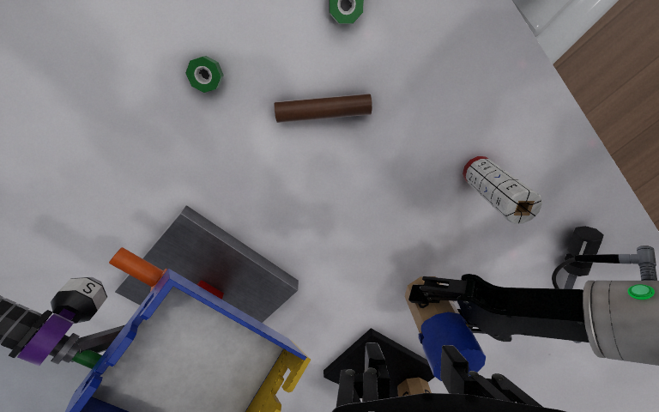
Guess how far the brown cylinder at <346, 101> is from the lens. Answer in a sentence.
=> The camera is 11.5 inches from the brown cylinder at <346, 101>.
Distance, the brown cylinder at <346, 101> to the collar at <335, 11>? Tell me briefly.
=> About 2.7 inches.
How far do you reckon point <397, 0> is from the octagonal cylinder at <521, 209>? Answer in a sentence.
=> It comes to 7.8 inches.
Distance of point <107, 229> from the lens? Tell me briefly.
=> 13.9 inches from the camera.
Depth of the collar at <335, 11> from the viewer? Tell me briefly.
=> 10.4 inches, roughly.
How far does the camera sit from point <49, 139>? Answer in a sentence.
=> It's about 12.1 inches away.
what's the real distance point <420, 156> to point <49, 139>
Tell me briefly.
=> Roughly 13.6 inches in a straight line.
